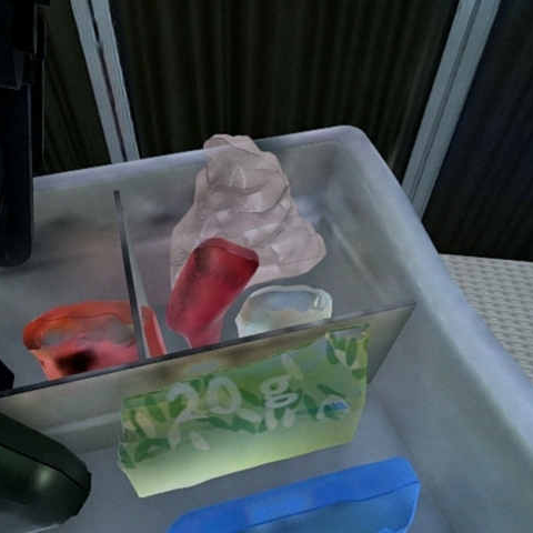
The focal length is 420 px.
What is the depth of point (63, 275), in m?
0.121
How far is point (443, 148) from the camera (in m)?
0.582
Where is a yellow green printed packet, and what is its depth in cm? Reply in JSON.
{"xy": [313, 391], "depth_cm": 8.6}
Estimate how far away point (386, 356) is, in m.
0.104
